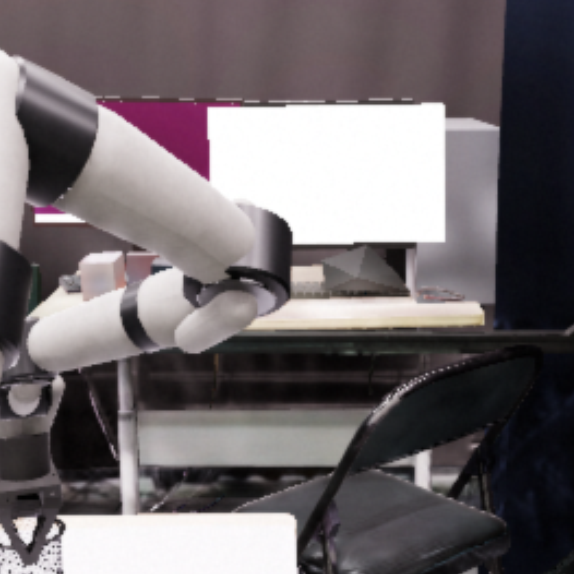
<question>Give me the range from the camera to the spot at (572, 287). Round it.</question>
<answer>2.3 m</answer>
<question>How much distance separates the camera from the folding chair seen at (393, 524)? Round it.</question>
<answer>2.1 m</answer>
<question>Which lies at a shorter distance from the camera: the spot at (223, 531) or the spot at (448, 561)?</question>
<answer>the spot at (223, 531)</answer>
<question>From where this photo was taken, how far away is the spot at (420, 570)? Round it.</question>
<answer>1.9 m</answer>
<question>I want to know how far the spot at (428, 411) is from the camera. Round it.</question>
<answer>1.9 m</answer>
